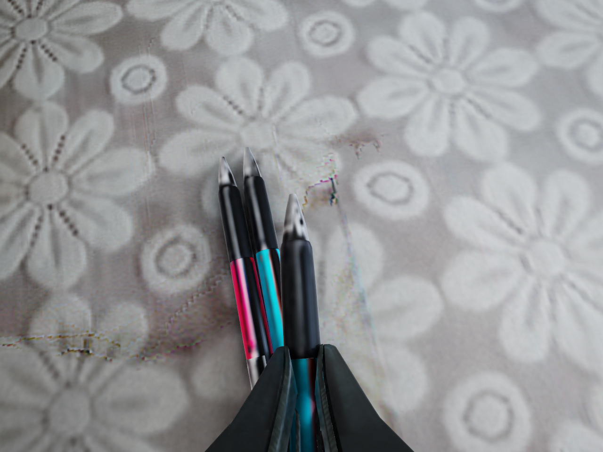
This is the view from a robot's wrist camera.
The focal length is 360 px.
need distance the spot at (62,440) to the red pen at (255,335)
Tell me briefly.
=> That's roughly 81 millimetres.
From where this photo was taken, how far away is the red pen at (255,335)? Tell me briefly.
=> Roughly 136 millimetres from the viewpoint.
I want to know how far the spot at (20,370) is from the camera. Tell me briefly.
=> Close to 141 millimetres.
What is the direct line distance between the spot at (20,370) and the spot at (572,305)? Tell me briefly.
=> Around 225 millimetres, point to point.
